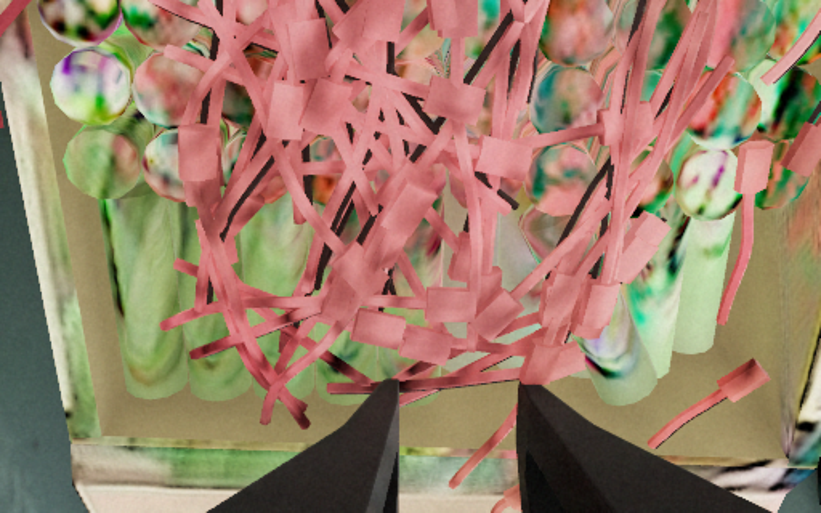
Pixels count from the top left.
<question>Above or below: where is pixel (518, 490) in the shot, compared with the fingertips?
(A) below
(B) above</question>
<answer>A</answer>
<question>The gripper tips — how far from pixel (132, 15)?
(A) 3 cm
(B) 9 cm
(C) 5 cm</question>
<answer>B</answer>
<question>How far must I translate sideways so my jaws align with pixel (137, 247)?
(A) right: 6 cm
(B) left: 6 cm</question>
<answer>B</answer>
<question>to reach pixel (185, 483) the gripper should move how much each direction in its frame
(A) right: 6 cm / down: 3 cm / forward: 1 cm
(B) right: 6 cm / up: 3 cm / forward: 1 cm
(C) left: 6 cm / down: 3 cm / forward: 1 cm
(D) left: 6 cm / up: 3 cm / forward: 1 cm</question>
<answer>C</answer>
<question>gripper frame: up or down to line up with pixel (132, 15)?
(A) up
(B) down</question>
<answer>A</answer>
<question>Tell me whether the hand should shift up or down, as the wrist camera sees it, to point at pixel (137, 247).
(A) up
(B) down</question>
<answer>A</answer>
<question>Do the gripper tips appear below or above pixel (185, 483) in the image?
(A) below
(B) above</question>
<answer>B</answer>
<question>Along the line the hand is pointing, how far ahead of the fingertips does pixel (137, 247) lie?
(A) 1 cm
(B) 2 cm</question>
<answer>B</answer>
